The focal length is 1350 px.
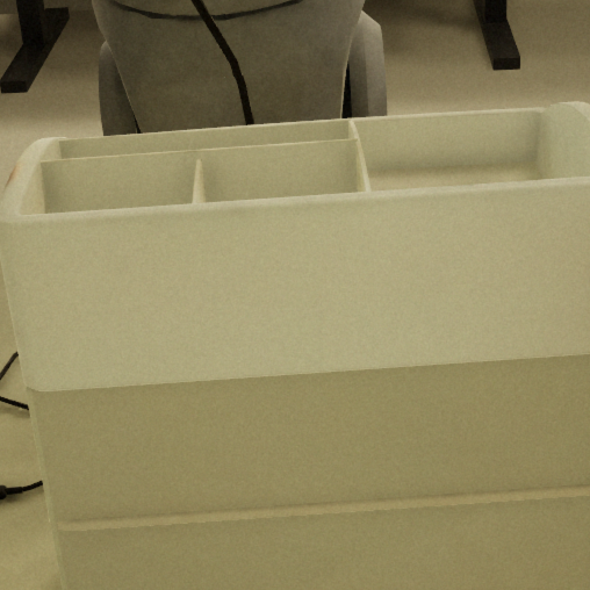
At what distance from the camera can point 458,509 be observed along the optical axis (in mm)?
536

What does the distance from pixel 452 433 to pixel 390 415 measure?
0.084ft

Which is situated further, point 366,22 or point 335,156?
point 366,22

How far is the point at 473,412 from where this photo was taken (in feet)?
1.689

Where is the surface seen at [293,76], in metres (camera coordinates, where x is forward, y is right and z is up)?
(1.038, -0.001, 0.168)

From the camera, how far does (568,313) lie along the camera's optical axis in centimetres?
49.3

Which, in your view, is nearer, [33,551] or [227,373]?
[227,373]

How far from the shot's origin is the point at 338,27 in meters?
1.048

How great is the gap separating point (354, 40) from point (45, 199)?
64.4cm

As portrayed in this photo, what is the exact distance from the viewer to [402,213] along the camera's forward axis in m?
0.472

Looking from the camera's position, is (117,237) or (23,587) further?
(23,587)

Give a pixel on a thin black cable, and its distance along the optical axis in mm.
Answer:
[5,493], 770 mm

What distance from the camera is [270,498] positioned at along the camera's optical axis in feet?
1.742

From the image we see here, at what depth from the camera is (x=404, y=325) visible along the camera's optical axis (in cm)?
49.4

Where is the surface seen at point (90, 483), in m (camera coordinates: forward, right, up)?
(0.525, -0.079, -0.073)

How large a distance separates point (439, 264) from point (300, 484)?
109 mm

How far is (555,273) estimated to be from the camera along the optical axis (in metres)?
0.485

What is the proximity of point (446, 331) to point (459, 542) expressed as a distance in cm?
10.0
